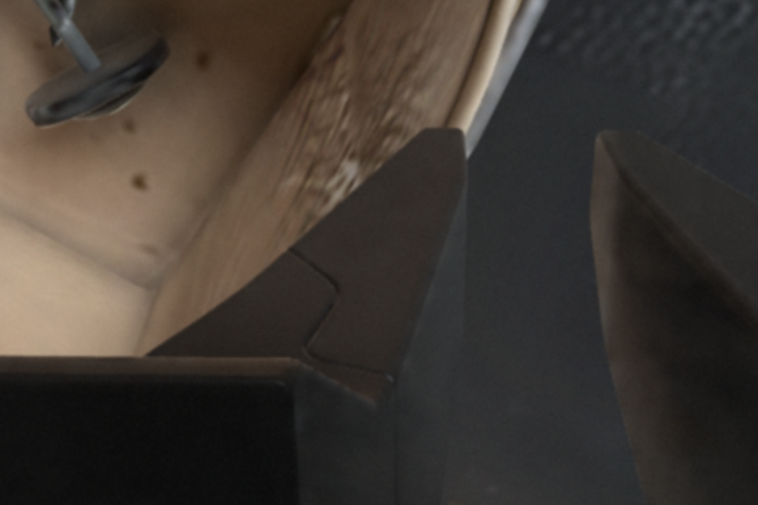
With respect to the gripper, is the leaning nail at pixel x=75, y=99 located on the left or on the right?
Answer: left
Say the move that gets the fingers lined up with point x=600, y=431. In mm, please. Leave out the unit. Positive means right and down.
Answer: [27, 115]
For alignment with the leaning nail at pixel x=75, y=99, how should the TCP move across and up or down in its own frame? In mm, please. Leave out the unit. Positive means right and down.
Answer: [-67, 20]
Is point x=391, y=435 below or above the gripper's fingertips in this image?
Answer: below
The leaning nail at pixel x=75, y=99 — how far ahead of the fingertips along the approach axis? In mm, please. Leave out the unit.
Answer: 62
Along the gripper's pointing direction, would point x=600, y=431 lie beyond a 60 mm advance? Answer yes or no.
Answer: yes
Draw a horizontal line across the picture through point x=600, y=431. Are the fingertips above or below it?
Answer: above
